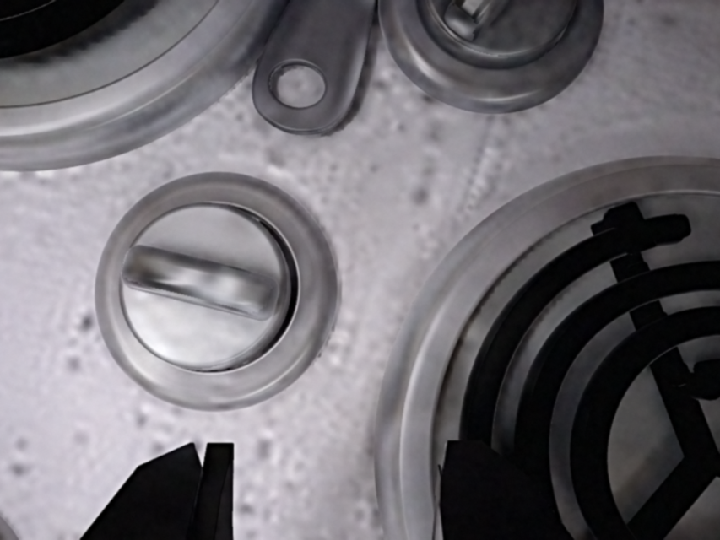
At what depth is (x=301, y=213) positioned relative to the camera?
0.15 meters

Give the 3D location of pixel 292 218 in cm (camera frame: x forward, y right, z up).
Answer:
(14.7, -1.5, 1.2)

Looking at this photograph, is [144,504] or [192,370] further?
[192,370]

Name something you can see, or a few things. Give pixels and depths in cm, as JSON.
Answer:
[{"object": "grey spoon", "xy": [308, 43], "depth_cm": 15.5}, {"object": "stove knob", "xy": [227, 293], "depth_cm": 12.9}]

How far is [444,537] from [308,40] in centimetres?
12.0

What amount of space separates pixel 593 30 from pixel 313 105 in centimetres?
6.9

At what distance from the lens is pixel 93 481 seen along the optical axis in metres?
0.14

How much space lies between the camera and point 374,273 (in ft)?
0.50

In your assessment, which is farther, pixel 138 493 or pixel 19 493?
pixel 19 493

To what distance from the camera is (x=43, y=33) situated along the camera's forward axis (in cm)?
13.9

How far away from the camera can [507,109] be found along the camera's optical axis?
0.16 m

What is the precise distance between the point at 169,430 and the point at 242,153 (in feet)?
0.22

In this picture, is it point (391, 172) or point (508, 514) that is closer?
point (508, 514)

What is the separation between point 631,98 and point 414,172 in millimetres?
56

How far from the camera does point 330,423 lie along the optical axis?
0.15m

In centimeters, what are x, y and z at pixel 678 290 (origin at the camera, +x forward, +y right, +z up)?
(13.5, 6.5, -0.4)

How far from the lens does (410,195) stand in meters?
0.15

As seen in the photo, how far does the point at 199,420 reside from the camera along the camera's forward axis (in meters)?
0.14
